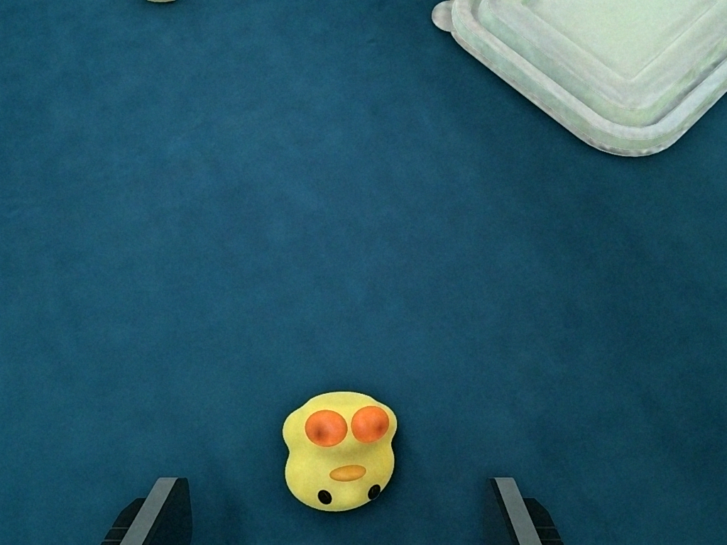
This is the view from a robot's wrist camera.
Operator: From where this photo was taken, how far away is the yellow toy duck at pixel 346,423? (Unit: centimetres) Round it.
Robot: 16 cm.
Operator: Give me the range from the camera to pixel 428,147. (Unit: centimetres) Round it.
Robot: 23 cm.
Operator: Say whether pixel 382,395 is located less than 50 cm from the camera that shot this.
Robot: Yes.
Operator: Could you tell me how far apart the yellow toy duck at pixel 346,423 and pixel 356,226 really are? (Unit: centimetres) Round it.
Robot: 9 cm.
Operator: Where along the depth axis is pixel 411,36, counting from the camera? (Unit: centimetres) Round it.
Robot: 25 cm.
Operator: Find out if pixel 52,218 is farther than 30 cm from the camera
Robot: No.
